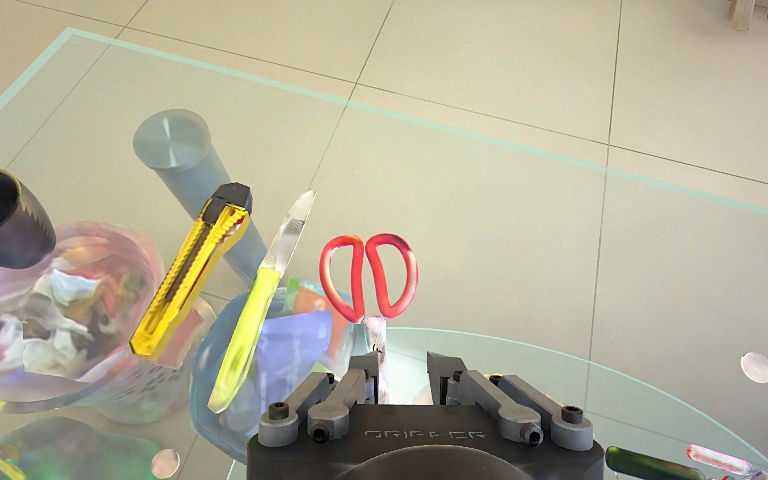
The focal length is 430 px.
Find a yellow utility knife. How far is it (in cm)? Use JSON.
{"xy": [205, 248], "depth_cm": 33.4}
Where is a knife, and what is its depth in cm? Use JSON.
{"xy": [238, 369], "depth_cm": 30.1}
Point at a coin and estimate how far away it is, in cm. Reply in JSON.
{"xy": [169, 460], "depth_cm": 28.1}
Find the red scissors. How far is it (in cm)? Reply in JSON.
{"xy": [376, 333], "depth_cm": 31.8}
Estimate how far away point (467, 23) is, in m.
1.113
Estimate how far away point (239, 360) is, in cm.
30.3
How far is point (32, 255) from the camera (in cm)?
32.4
